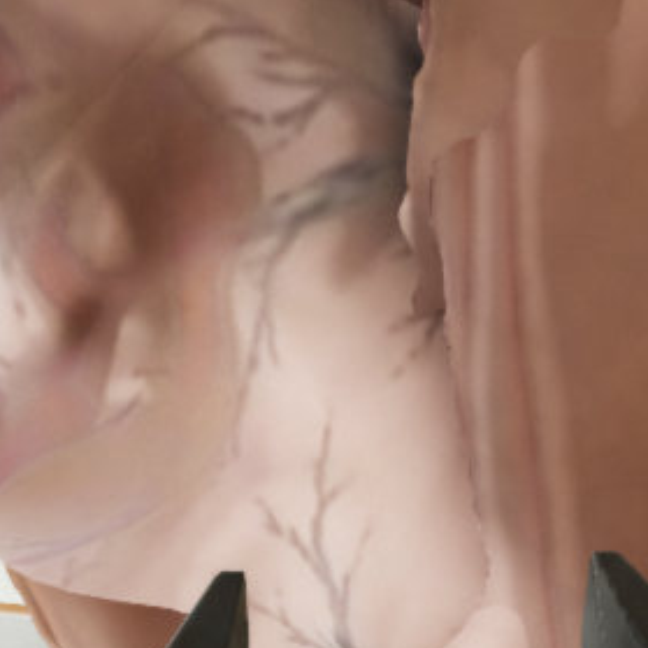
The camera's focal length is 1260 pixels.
How far into the scene is point x=393, y=40, counting from the camera?
A) 22 cm
B) 13 cm
A
depth from camera for point x=312, y=166
A) 47 cm
B) 23 cm
B
Distance of point x=133, y=428 from the lens?
A) 24 cm
B) 9 cm
C) 5 cm
D) 15 cm
A
Length of the straight line joining point x=161, y=416 and point x=393, y=40?
A) 5 cm
B) 8 cm
C) 14 cm
B
How far off is point x=193, y=437 from whoever took this picture?
A) 24 cm
B) 43 cm
A
